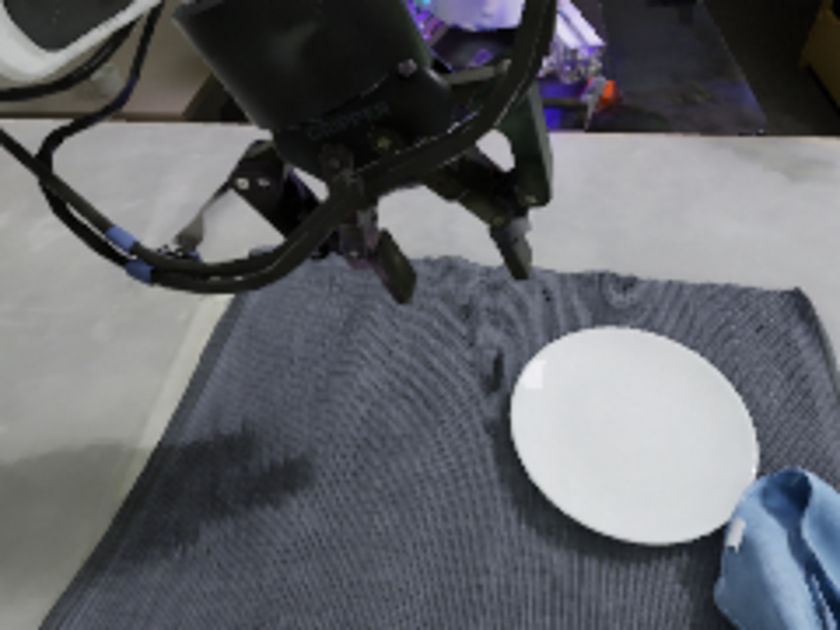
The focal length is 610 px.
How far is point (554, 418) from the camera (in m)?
0.365
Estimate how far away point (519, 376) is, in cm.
38.9
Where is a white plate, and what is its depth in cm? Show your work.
Position in the image: (628, 442)
Edges: (511, 435), (756, 435)
Span in the image = 756 - 511 = 245 px
Real span: about 13.9 cm
Distance = focal length * real span / span in the image = 610 * 13.9 / 245 = 34.6 cm
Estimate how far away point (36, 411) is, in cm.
39.0
